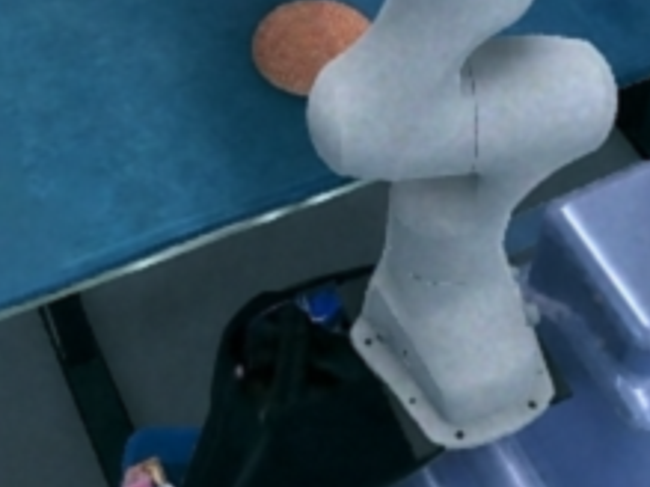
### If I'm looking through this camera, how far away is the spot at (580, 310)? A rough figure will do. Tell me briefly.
The spot at (580, 310) sits about 1.4 m away.

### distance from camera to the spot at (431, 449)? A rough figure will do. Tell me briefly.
The depth is 1.2 m.

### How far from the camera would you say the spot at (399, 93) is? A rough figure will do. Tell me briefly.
Looks like 1.0 m.

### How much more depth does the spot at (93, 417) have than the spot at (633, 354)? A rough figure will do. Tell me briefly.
That's about 0.7 m.

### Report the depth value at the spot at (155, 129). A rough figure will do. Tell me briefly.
The spot at (155, 129) sits about 1.4 m away.

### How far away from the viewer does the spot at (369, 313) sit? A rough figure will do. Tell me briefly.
It's 1.3 m away.

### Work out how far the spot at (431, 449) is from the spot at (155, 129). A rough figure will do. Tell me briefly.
That's roughly 0.5 m.

